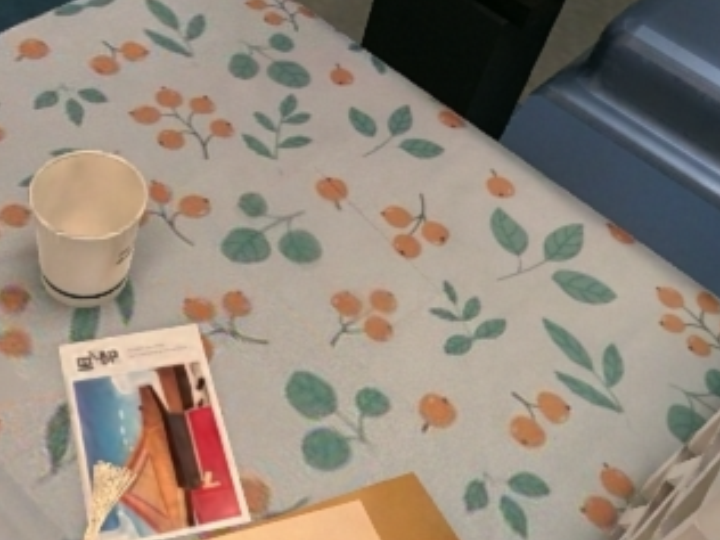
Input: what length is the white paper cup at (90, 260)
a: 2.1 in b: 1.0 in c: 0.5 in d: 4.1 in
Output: d
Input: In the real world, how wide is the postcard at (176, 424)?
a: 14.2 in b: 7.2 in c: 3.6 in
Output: c
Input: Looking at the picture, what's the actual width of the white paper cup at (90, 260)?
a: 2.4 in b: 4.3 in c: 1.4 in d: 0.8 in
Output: a
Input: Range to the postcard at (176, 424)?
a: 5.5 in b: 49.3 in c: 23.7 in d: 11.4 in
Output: c
